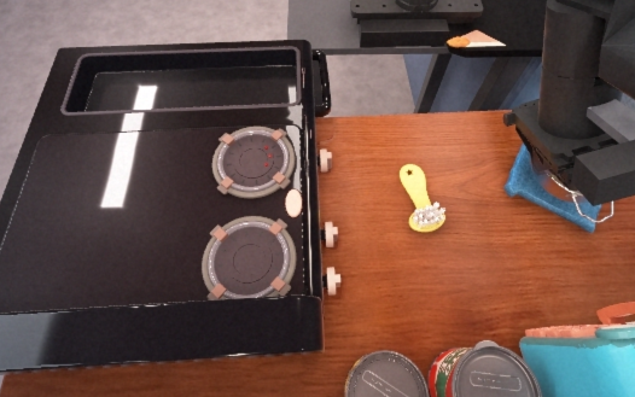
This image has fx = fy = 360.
Work out how far the yellow brush at [424, 222] is from the stove burner at [251, 245].
A. 12.1 inches B. 7.2 inches
-> B.
The point at [611, 330] or the yellow brush at [424, 222]: which one is farther away from the camera?
A. the yellow brush at [424, 222] B. the point at [611, 330]
-> A.
Which is farther away in this picture, the point at [361, 279] or the point at [38, 358]?
A. the point at [361, 279] B. the point at [38, 358]
-> A.
Can you tell me which is farther away, the point at [106, 42] or the point at [561, 273]?
A. the point at [561, 273] B. the point at [106, 42]
-> B.
